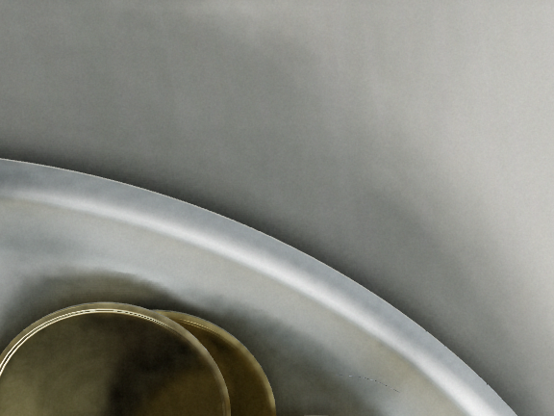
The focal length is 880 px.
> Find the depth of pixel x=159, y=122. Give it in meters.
0.115
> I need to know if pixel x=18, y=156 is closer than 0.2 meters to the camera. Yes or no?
Yes.
